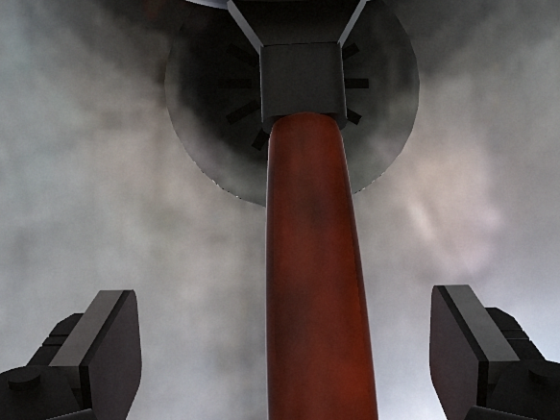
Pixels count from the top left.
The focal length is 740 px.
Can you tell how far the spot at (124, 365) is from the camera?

Roughly 5.6 inches from the viewpoint.

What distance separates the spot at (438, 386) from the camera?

That's 5.9 inches.

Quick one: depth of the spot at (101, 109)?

About 12.3 inches.

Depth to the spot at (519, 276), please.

11.6 inches, roughly.

